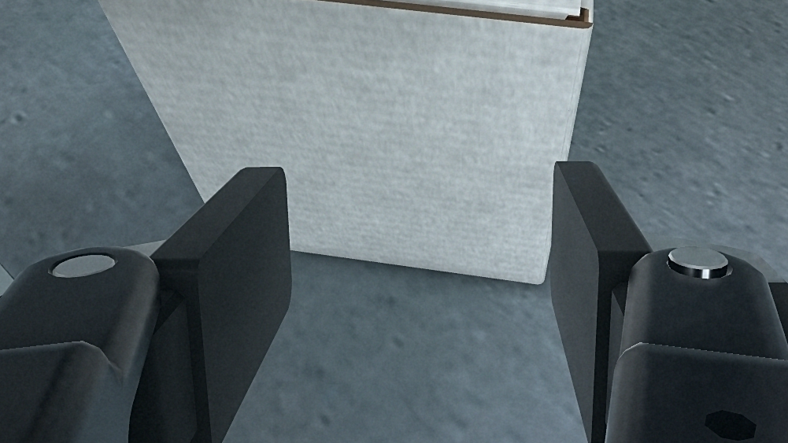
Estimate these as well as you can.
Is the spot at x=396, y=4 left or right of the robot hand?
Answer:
Left, as far as I can tell.
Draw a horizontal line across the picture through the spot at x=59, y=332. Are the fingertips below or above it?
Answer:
The fingertips appear above the spot at x=59, y=332 in the picture.
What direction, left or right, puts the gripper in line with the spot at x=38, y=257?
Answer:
I'd say left.
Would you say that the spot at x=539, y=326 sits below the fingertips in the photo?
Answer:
Yes.
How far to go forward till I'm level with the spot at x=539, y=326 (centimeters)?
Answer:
I'd say 16.2 centimeters.
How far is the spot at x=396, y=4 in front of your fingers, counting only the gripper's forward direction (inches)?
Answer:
The spot at x=396, y=4 is 3.5 inches ahead.
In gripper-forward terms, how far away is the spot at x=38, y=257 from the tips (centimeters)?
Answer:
Something like 18.6 centimeters.
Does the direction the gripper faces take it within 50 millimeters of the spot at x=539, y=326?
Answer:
no
